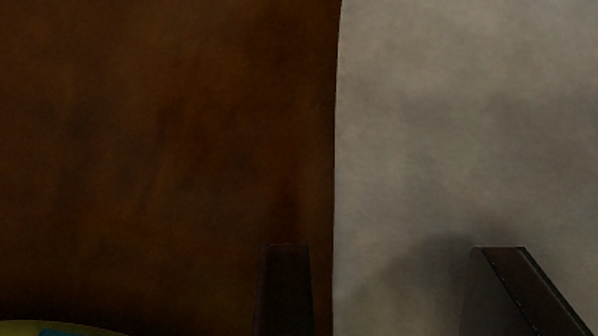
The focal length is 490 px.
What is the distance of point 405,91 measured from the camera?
0.246ft

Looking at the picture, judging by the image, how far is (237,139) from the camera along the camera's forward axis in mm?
81

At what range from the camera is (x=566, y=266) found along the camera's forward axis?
3.45 inches

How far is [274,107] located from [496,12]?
36 mm

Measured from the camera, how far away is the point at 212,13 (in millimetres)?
73

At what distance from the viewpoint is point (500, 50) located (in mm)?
72

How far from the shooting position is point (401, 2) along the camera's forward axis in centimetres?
7.0

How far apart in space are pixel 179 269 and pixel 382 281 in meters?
0.038

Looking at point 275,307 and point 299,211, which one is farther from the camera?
point 299,211

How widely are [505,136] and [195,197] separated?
0.172 ft

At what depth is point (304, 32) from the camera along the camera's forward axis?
74 mm

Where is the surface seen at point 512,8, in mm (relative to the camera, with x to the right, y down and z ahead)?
(31, -23, 70)

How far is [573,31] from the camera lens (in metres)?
0.071

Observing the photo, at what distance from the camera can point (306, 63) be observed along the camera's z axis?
7.6 cm

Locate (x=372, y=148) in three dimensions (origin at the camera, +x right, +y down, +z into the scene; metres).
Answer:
(0.012, -0.003, 0.080)

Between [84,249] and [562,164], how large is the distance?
0.083 metres

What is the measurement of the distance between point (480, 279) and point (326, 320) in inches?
1.38

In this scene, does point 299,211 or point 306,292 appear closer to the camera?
point 306,292

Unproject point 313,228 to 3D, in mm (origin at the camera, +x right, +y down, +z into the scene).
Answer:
(3, 11, 89)
